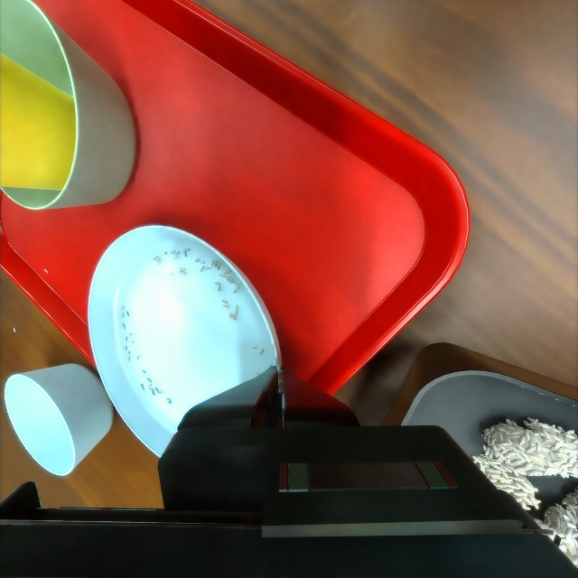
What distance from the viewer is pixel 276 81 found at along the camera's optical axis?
12.3 cm

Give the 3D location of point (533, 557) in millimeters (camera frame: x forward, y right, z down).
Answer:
(34, 38, 41)

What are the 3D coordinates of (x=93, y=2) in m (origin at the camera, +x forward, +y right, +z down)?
(0.163, -0.144, -0.212)

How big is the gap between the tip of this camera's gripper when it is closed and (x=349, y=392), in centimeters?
5.9

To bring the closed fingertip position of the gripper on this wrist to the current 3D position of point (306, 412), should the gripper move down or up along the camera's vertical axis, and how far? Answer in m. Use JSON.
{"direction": "up", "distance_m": 0.020}

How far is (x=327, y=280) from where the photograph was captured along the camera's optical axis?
144mm

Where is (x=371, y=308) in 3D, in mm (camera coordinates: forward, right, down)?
(138, 52, 12)

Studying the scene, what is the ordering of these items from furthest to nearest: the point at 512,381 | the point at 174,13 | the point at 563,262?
the point at 174,13
the point at 563,262
the point at 512,381

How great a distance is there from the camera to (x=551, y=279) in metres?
0.111

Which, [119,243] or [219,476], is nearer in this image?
[219,476]

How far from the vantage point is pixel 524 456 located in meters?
0.112

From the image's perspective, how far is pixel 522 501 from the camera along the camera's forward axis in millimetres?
123

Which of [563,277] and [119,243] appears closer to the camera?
[563,277]

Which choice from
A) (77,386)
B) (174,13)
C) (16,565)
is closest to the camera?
(16,565)

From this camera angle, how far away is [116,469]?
0.292 meters

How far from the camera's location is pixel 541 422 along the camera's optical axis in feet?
0.399

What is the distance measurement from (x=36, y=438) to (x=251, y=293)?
1.185 feet

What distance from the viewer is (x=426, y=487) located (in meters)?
0.041

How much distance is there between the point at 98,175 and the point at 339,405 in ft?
0.666

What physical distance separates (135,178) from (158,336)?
0.133 metres

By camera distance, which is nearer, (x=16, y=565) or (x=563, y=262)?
(x=16, y=565)

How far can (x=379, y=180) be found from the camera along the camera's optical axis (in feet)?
0.405

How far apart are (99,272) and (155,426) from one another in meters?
0.141

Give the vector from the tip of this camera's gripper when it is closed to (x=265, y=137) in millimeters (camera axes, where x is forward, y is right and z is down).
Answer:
(5, -10, -150)

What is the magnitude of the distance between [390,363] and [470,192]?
0.354ft

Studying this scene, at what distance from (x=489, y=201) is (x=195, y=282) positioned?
18.3 cm

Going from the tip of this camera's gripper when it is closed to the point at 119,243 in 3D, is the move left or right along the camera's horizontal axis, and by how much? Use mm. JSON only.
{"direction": "left", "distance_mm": 118}
